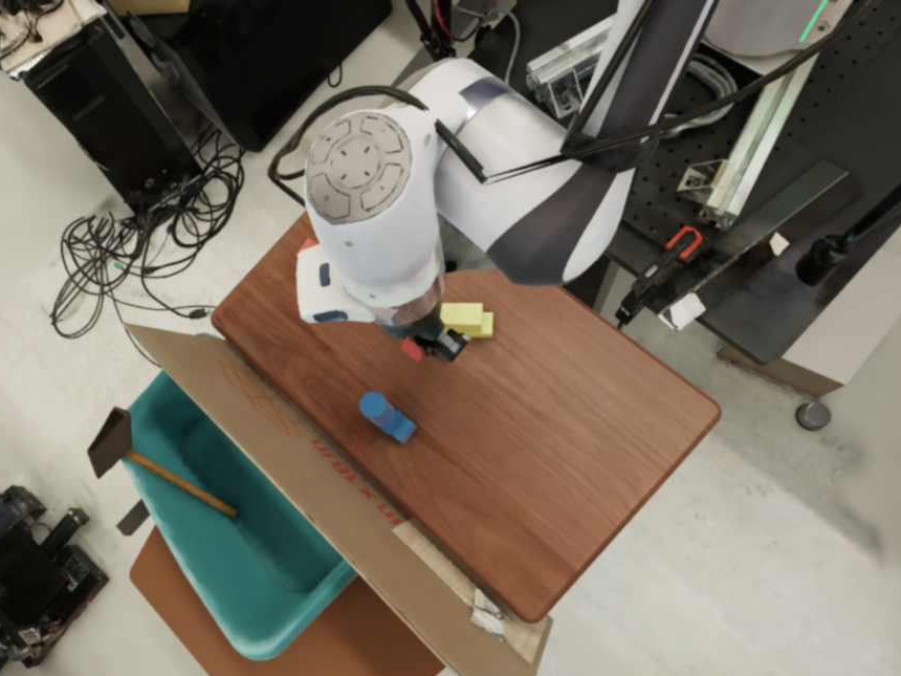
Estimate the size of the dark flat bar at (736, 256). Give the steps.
Actual size: about 29.1 cm
Endpoints: (658, 317), (846, 171)
Size in the image = sqrt((846 - 658)^2 + (317 - 171)^2) = 238 px
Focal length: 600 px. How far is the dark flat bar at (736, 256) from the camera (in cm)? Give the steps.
Depth = focal length * actual size / size in the image = 600 * 29.1 / 238 = 73.4 cm
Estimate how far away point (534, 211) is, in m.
0.375
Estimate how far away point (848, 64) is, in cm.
76.8
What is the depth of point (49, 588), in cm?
152.1
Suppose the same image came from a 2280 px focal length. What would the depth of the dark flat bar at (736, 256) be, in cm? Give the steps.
Depth = focal length * actual size / size in the image = 2280 * 29.1 / 238 = 278.8 cm
